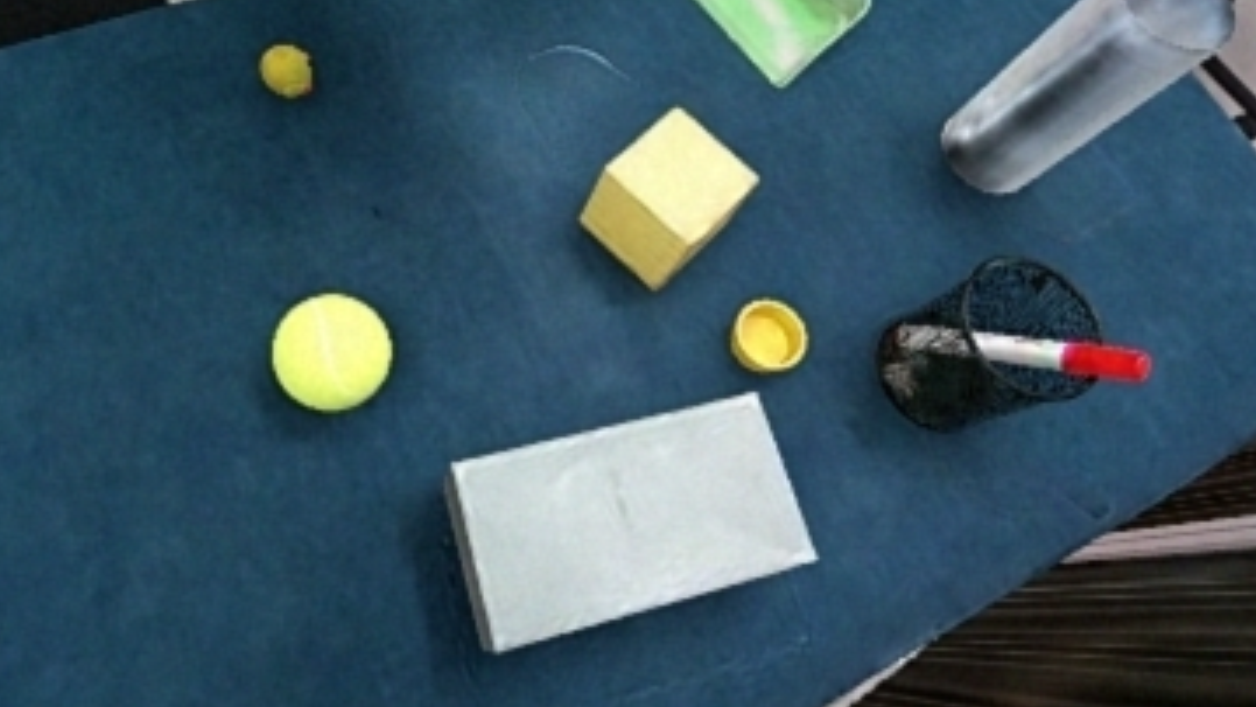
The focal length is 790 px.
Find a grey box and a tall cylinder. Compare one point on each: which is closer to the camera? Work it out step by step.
Grey box: pixel (628, 551), depth ≈ 40.8 cm
Tall cylinder: pixel (1040, 110), depth ≈ 52.7 cm
Comparison: 40.8 < 52.7
Closer: grey box
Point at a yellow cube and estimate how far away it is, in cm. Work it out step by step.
Position in the image: (638, 187)
Opposite edges: (609, 251), (716, 143)
Size in pixels = √((716 - 609)² + (251 - 143)²) = 152 px
Real size ≈ 9.7 cm
Distance from the camera = focal length × real size / size in pixels = 790 × 9.7 / 152 = 50.4 cm
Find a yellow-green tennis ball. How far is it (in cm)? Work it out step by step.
Position in the image: (330, 355)
Opposite edges: (273, 351), (391, 351)
Size in pixels = 391 - 273 = 118 px
Real size ≈ 6.4 cm
Distance from the camera = focal length × real size / size in pixels = 790 × 6.4 / 118 = 42.8 cm
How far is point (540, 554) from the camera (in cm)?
40.1
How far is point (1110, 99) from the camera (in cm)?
49.6
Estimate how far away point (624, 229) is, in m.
0.51
